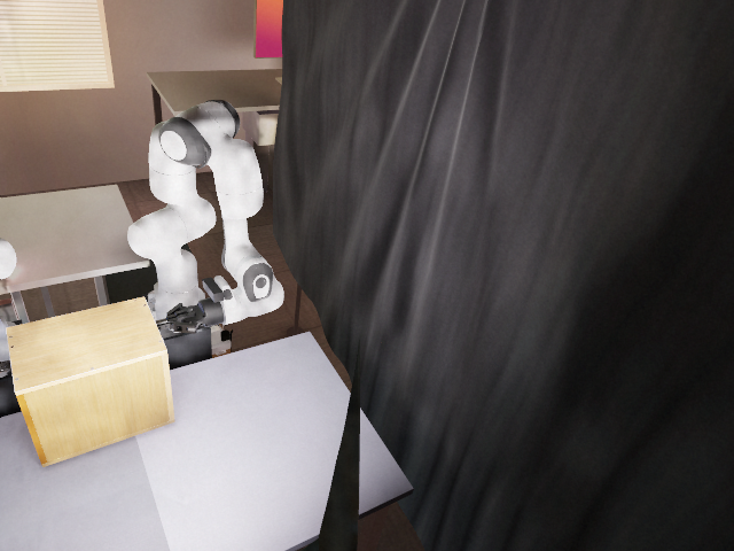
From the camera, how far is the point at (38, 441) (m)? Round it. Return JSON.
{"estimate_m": 1.18}
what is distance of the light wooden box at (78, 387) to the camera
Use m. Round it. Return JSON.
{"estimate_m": 1.16}
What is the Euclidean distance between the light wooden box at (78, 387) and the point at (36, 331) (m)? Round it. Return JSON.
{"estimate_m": 0.18}
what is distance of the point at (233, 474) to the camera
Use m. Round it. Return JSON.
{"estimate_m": 1.29}
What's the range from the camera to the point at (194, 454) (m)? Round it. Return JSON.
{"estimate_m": 1.32}
